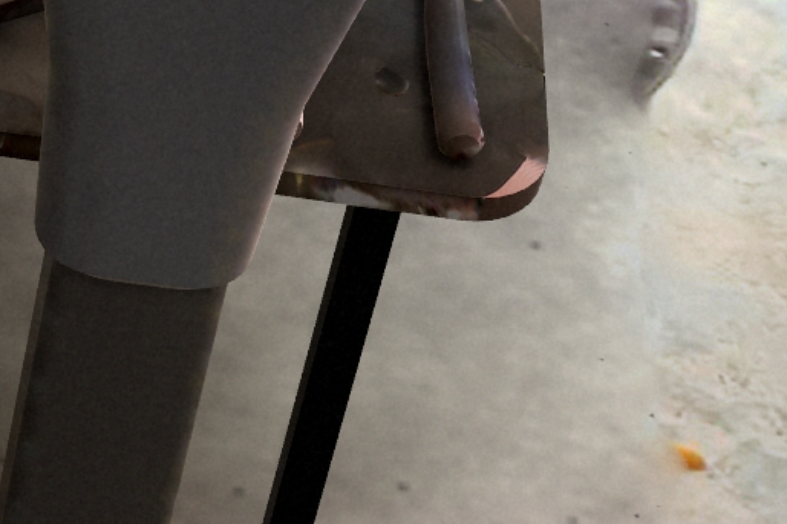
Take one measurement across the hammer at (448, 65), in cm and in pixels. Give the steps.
Real span ≈ 3.4 cm
Edges: (427, 68), (471, 62)
Apparent span = √((471 − 427)² + (68 − 62)²) = 44 px
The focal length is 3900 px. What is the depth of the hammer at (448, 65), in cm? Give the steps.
Depth = focal length × real span ÷ apparent span = 3900 × 3.4 ÷ 44 = 301.4 cm
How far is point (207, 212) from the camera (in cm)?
257.1
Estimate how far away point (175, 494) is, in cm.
278.5
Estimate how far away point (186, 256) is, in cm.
260.0
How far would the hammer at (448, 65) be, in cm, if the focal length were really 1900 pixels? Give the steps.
Depth = focal length × real span ÷ apparent span = 1900 × 3.4 ÷ 44 = 146.8 cm
